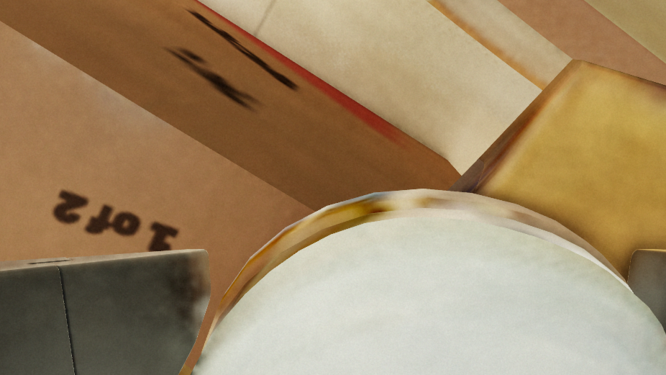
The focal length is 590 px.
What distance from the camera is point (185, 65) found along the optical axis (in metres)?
0.320

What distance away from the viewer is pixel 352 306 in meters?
0.089

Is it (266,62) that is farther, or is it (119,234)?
(266,62)

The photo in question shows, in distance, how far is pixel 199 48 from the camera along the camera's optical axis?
40.1 centimetres

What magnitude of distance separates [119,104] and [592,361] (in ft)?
0.560

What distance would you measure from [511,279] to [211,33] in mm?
473

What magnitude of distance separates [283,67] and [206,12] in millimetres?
127

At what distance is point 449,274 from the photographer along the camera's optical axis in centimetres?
8.8

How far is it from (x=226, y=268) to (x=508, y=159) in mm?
131

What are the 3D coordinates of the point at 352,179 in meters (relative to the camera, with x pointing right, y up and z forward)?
(0.010, 0.004, 0.304)

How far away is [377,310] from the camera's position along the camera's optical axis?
9.0 centimetres

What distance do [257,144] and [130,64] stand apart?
63 millimetres

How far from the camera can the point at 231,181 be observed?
8.32 inches

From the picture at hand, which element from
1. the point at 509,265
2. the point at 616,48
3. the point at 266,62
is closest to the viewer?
the point at 509,265

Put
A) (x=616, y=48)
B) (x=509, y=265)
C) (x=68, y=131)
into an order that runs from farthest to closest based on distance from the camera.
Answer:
(x=616, y=48), (x=68, y=131), (x=509, y=265)

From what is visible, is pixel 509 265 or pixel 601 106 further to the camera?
pixel 601 106

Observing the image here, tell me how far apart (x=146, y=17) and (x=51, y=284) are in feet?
1.158

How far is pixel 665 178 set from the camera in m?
0.117

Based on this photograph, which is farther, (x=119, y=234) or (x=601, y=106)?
(x=119, y=234)

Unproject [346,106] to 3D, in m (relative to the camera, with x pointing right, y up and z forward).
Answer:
(0.014, 0.088, 0.643)

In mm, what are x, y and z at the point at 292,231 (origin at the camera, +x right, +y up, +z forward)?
(-8, -9, 115)

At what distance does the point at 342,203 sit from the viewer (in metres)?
0.118

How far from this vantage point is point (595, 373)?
0.092 meters
